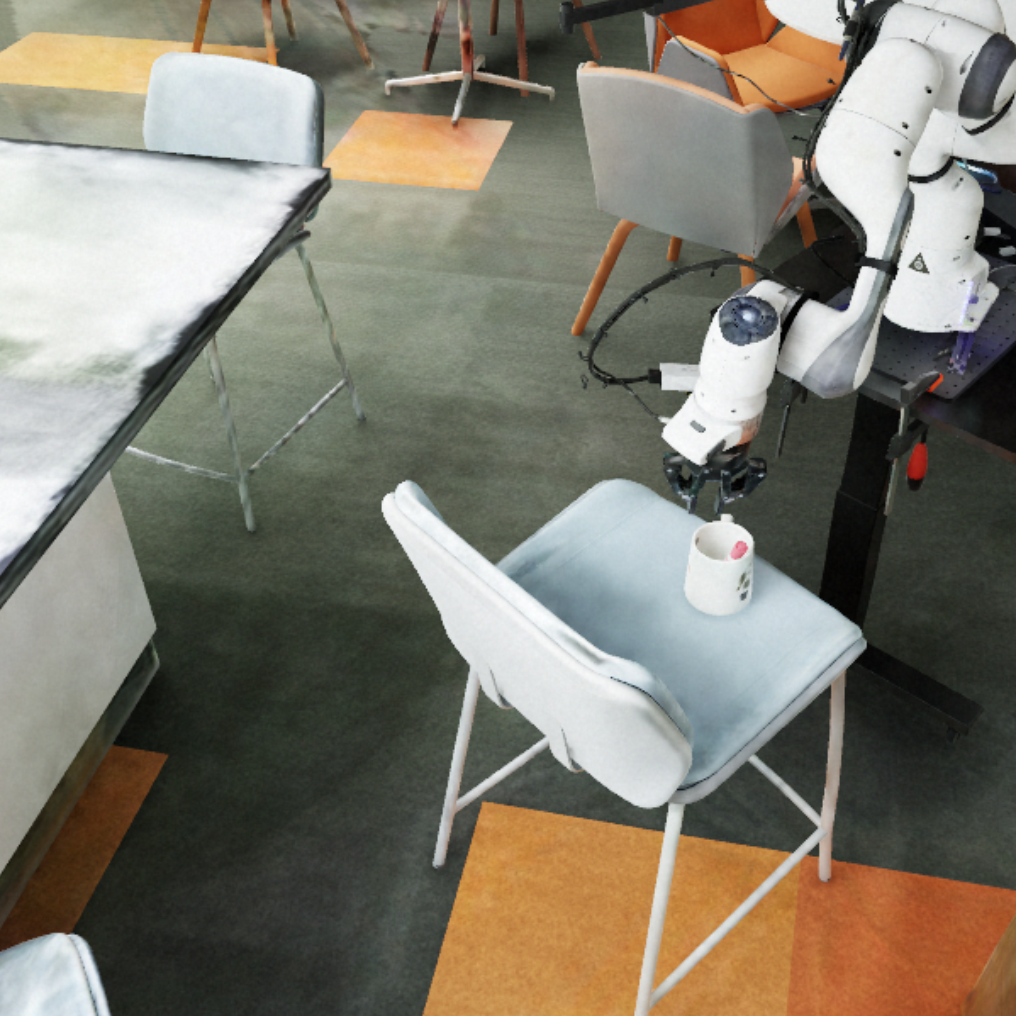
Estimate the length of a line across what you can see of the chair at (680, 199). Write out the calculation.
Real span ≈ 54.7 cm
Opposite edges: (597, 198), (807, 202)
Apparent span = √((807 − 597)² + (202 − 198)²) = 210 px
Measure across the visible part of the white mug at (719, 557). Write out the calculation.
Real span ≈ 13.5 cm
Opposite edges: (719, 520), (719, 615)
Apparent span = 615 − 520 = 95 px
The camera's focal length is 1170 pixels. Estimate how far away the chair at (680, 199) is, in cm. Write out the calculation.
Depth = focal length × real span / apparent span = 1170 × 54.7 / 210 = 304.8 cm
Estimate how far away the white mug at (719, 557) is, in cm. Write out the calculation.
Depth = focal length × real span / apparent span = 1170 × 13.5 / 95 = 166.3 cm
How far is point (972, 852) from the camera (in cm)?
206.0
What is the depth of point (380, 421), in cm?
306.1
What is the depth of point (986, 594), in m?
2.560
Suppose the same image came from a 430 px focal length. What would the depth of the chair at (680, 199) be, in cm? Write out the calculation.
Depth = focal length × real span / apparent span = 430 × 54.7 / 210 = 112.0 cm
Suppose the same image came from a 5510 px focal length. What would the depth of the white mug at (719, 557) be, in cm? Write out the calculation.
Depth = focal length × real span / apparent span = 5510 × 13.5 / 95 = 783.0 cm
